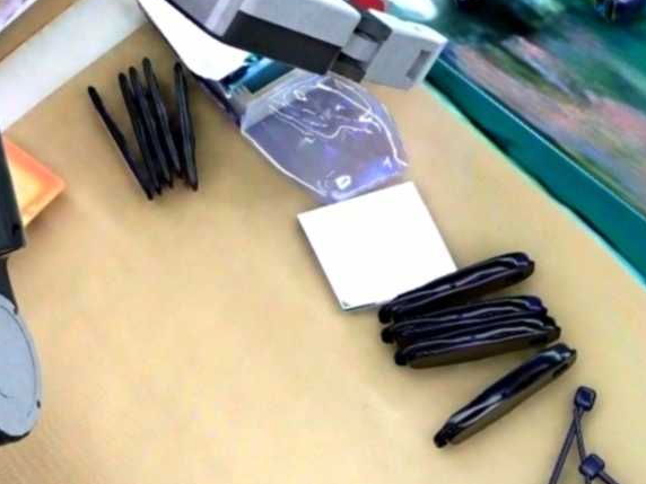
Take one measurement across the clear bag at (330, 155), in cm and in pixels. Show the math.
Actual size ≈ 8.7 cm
Opposite edges: (297, 82), (350, 198)
Size in pixels = √((350 - 297)² + (198 - 82)²) = 128 px
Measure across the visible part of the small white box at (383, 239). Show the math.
Actual size ≈ 8.2 cm
Opposite edges: (321, 268), (431, 217)
Size in pixels = √((431 - 321)² + (268 - 217)²) = 121 px
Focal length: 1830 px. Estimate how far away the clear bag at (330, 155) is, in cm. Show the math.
Depth = focal length × actual size / size in pixels = 1830 × 8.7 / 128 = 124.4 cm
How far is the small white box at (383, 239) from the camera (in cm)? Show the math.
Depth = focal length × actual size / size in pixels = 1830 × 8.2 / 121 = 124.0 cm
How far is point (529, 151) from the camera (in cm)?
125.6
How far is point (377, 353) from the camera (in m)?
1.197
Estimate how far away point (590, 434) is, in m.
1.152
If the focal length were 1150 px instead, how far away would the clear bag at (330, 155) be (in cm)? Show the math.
Depth = focal length × actual size / size in pixels = 1150 × 8.7 / 128 = 78.2 cm
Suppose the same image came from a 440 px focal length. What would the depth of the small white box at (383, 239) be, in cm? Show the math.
Depth = focal length × actual size / size in pixels = 440 × 8.2 / 121 = 29.8 cm
